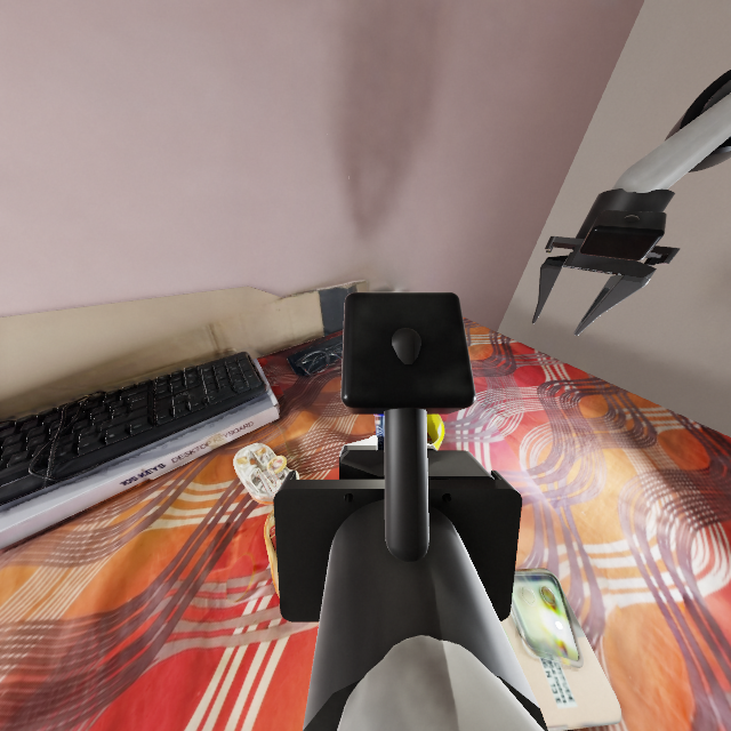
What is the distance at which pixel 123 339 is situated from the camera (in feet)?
1.201

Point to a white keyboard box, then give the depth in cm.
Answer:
(79,492), 25.1 cm

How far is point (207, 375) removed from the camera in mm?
378

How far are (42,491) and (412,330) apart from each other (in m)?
0.458

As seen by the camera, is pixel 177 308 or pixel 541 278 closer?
pixel 541 278

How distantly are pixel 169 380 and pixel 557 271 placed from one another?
0.589 m

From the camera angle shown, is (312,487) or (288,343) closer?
(312,487)

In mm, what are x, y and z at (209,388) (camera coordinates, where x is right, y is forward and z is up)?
(-253, 352, -38)

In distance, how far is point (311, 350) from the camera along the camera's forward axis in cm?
50.7

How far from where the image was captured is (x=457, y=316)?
73 mm

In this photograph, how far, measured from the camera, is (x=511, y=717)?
1.41 inches

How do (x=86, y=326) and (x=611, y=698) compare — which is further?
(x=86, y=326)

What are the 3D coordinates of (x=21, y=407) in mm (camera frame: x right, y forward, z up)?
(-523, 329, -63)

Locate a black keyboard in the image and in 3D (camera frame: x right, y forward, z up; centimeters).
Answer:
(42, 452), at (-39.2, 26.3, -10.6)

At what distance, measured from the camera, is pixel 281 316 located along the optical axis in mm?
494

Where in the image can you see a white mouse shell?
(248, 463)

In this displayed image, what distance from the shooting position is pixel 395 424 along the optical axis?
0.067 meters

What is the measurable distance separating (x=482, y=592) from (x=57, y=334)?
572 millimetres

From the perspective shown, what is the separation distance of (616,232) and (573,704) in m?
0.355

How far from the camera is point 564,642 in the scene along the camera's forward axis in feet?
0.582
